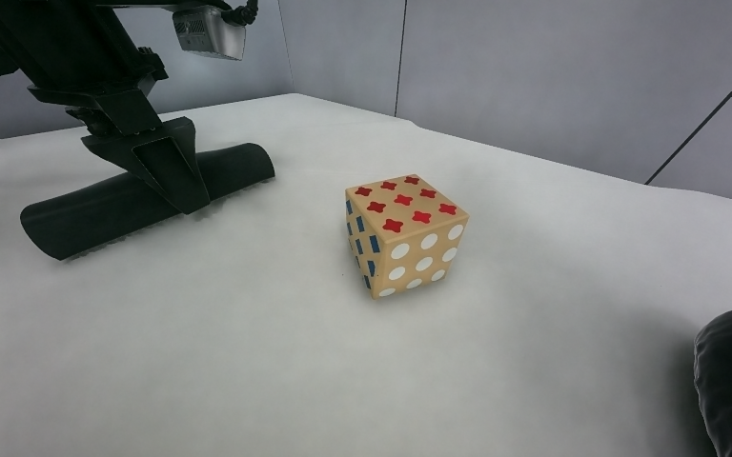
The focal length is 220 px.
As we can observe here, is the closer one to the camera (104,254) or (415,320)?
(415,320)

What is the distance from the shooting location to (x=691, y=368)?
120mm

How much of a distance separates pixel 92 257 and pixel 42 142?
36.5 cm

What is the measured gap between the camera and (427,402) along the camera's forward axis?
0.107m

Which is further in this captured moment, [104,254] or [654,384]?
[104,254]

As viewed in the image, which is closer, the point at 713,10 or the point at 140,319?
the point at 140,319

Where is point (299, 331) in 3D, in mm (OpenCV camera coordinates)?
(-39, 61, 132)

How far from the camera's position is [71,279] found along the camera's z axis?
15.6 centimetres

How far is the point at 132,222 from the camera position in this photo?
183 millimetres

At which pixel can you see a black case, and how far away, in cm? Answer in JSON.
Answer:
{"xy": [71, 216], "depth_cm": 15.8}

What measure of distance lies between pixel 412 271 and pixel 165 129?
18.0 centimetres

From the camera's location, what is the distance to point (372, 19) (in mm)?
411

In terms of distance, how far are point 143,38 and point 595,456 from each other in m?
0.740

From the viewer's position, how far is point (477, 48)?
0.334m

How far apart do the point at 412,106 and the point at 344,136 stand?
165 mm

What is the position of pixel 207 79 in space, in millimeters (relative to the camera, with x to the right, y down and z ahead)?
(-354, -333, 498)

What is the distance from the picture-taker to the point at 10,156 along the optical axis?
0.990 ft

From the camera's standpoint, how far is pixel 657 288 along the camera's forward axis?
15.9 cm

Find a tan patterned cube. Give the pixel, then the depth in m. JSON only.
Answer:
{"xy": [399, 252], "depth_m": 0.118}
